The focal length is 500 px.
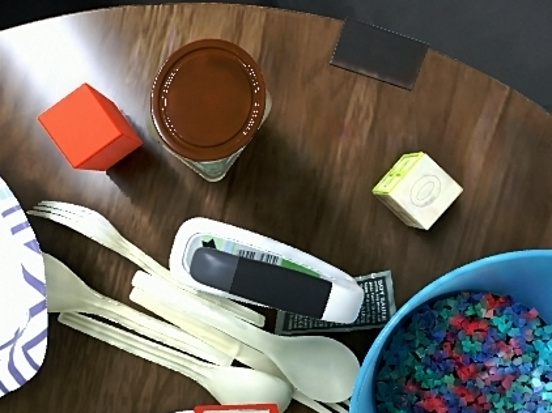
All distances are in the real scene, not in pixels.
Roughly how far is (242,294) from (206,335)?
73mm

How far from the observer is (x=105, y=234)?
274 mm

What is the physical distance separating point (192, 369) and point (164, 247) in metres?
0.076

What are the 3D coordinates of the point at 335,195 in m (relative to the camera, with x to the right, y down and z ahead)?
(0.034, -0.006, 0.302)

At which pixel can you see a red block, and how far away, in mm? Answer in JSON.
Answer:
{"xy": [81, 140], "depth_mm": 226}

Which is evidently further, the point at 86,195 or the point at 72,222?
the point at 86,195

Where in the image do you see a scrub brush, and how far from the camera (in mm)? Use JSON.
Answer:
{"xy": [306, 285], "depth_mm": 235}

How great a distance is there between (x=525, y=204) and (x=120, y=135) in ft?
0.779

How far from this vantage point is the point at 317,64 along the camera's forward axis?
0.297m

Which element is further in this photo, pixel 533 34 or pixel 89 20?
pixel 533 34

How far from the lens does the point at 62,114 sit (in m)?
0.225

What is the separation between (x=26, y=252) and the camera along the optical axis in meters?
0.238

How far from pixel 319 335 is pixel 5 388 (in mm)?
181

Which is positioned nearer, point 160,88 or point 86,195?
point 160,88

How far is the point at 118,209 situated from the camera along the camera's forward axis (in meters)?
0.287

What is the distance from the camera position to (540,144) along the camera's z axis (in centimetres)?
31.4

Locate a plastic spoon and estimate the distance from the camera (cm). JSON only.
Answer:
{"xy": [220, 382], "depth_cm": 28.8}

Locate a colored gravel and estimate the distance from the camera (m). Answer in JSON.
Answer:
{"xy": [501, 375], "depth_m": 0.297}

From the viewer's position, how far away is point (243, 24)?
0.292 m

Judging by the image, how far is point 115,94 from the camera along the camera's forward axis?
28.5 cm

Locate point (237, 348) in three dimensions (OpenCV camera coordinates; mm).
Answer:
(-24, 85, 289)
